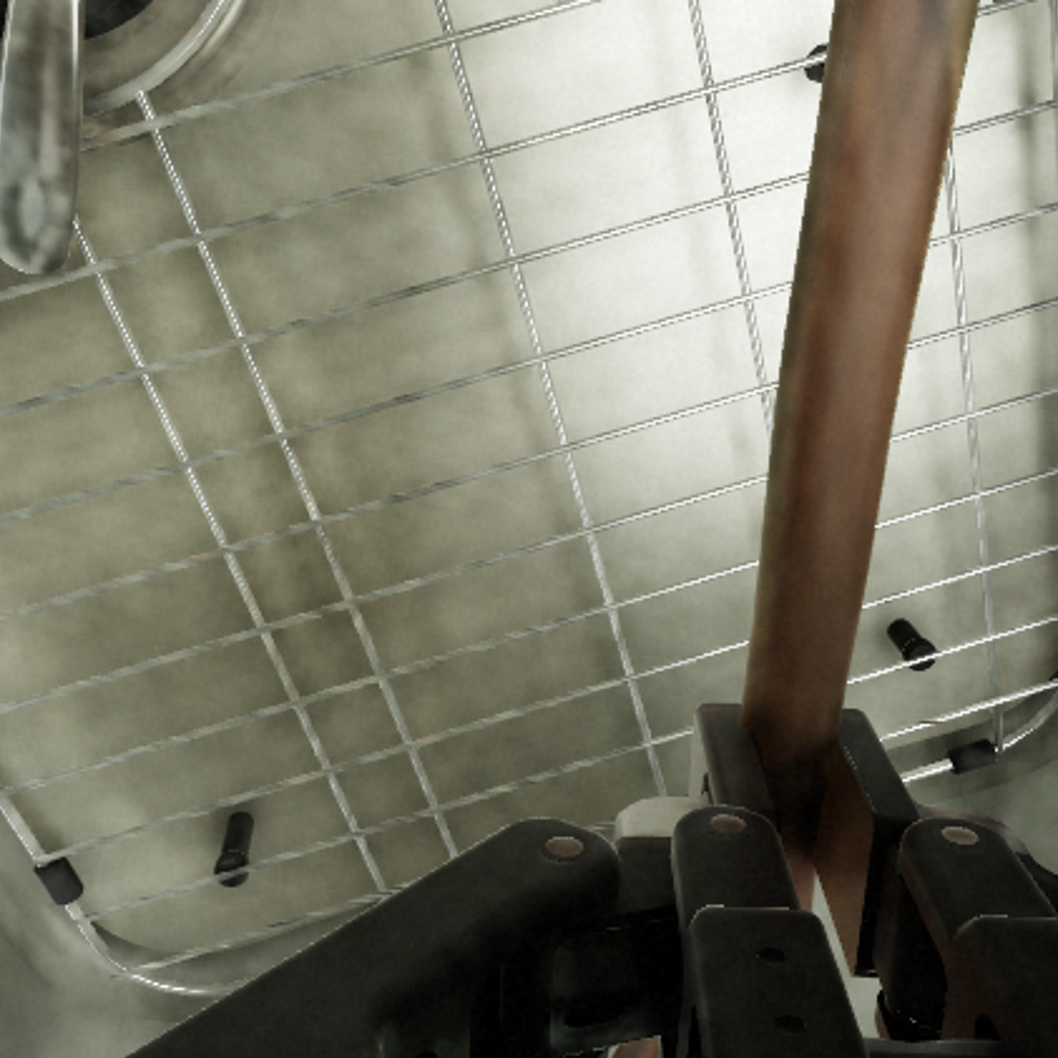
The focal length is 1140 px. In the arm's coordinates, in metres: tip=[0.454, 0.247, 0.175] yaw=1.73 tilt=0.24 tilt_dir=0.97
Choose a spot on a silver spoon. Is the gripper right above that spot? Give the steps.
Silver spoon: at (51, 56)
Going straight down, the gripper lands at: (573, 381)
Gap right in the image: about -0.125 m
Gap up in the image: about 0.084 m
Image right, in the arm's axes = (cos(yaw), sin(yaw)) = (cos(1.73), sin(1.73)) = (-0.159, 0.987)
Image up, in the arm's axes = (-sin(yaw), cos(yaw)) = (-0.987, -0.159)
Move = gap right * image right + gap up * image up = -0.125 * (-0.159, 0.987) + 0.084 * (-0.987, -0.159) = (-0.063, -0.137) m
Target = tip + move = (0.454, 0.247) + (-0.063, -0.137) = (0.391, 0.110) m
Length of the move = sqrt((-0.063)^2 + (-0.137)^2) = 0.151 m
Lined up (within 0.02 m)? 0.151 >= 0.02, so no
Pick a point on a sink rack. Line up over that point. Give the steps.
Sink rack: at (61, 883)
Going straight down, the gripper lands at: (573, 381)
Gap right in the image: about -0.162 m
Gap up in the image: about -0.156 m
Image right, in the arm's axes = (cos(yaw), sin(yaw)) = (cos(1.73), sin(1.73)) = (-0.159, 0.987)
Image up, in the arm's axes = (-sin(yaw), cos(yaw)) = (-0.987, -0.159)
Move = gap right * image right + gap up * image up = -0.162 * (-0.159, 0.987) + (-0.156) * (-0.987, -0.159) = (0.180, -0.135) m
Target = tip + move = (0.454, 0.247) + (0.180, -0.135) = (0.634, 0.112) m
Length of the move = sqrt(0.180^2 + (-0.135)^2) = 0.225 m
Lined up before moving (within 0.02 m)? 0.225 >= 0.02, so no
